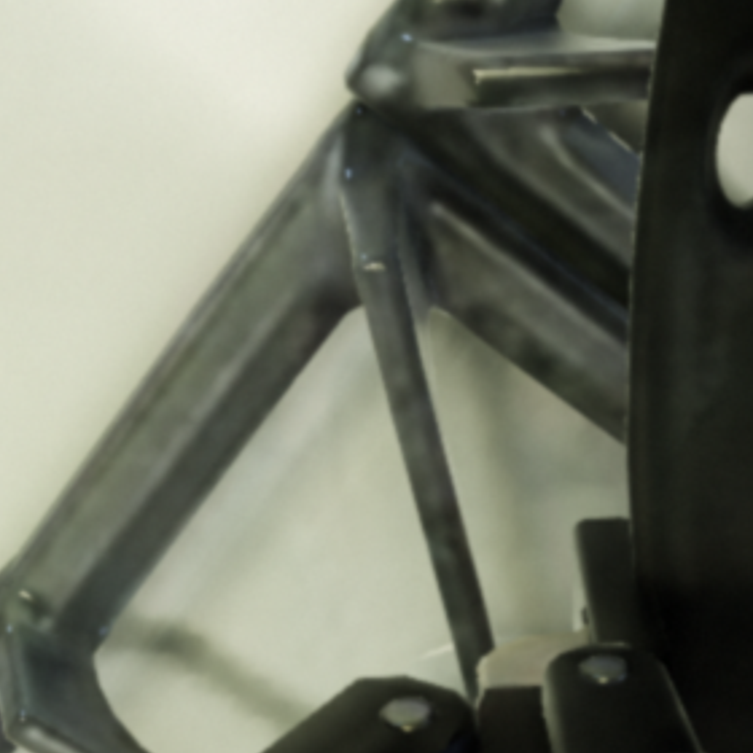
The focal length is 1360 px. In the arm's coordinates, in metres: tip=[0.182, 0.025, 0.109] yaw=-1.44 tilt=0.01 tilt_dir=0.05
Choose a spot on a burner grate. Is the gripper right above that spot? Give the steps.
Burner grate: pixel (498, 87)
Spot straight below the gripper: (629, 427)
Offset right in the image ≈ -0.021 m
Offset up in the image ≈ 0.059 m
Image right, in the arm's axes = (cos(yaw), sin(yaw)) = (cos(-1.44), sin(-1.44)) = (0.130, -0.991)
Image up, in the arm's axes = (-sin(yaw), cos(yaw)) = (0.991, 0.130)
Move = offset right × image right + offset up × image up = -0.021 × (0.130, -0.991) + 0.059 × (0.991, 0.130) = (0.056, 0.028) m
Target = tip + move = (0.182, 0.025) + (0.056, 0.028) = (0.238, 0.053) m
Length of the move = √(0.056² + 0.028²) = 0.063 m
Lined up (within 0.02 m)? 0.063 ≥ 0.02, so no
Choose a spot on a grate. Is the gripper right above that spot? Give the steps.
Grate: pixel (404, 248)
Spot straight below the gripper: (629, 427)
Offset right in the image ≈ -0.036 m
Offset up in the image ≈ 0.034 m
Image right, in the arm's axes = (cos(yaw), sin(yaw)) = (cos(-1.44), sin(-1.44)) = (0.130, -0.991)
Image up, in the arm's axes = (-sin(yaw), cos(yaw)) = (0.991, 0.130)
Move = offset right × image right + offset up × image up = -0.036 × (0.130, -0.991) + 0.034 × (0.991, 0.130) = (0.029, 0.040) m
Target = tip + move = (0.182, 0.025) + (0.029, 0.040) = (0.211, 0.065) m
Length of the move = √(0.029² + 0.040²) = 0.049 m
Lined up (within 0.02 m)? 0.049 ≥ 0.02, so no
